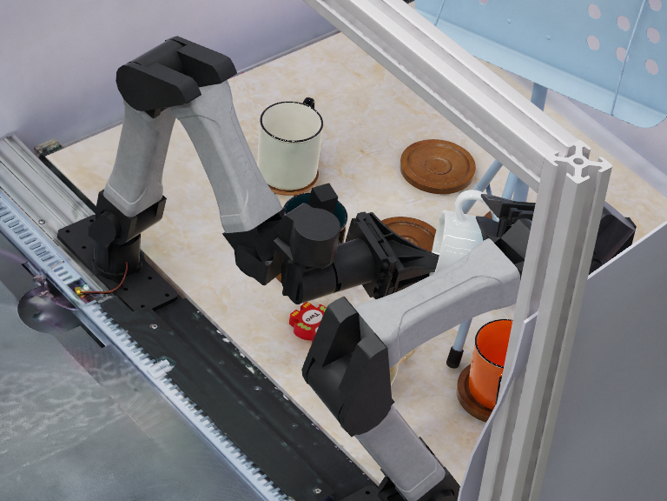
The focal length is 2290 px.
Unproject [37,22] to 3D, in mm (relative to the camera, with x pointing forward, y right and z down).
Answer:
(3224, -417, -321)

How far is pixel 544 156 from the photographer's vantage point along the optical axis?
182.7cm

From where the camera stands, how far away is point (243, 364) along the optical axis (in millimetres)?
3016

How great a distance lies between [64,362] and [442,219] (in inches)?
21.08

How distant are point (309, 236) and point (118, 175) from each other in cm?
34.1

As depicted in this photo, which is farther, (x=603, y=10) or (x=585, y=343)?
(x=603, y=10)

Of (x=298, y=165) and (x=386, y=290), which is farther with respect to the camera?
(x=298, y=165)

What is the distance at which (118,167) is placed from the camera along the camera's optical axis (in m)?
2.973

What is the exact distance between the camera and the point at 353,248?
285.0cm

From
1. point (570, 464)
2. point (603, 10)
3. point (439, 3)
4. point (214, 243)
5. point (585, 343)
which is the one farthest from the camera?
point (214, 243)

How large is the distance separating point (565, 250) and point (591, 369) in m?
0.285

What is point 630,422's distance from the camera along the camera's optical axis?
2.256 metres

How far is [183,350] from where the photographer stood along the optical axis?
301.2cm

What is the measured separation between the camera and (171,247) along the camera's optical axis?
317.4cm

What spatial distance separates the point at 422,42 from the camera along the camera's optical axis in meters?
1.941

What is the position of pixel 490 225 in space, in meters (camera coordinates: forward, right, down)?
(2.747, 0.188, -0.030)

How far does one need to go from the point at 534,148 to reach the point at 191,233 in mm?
1414
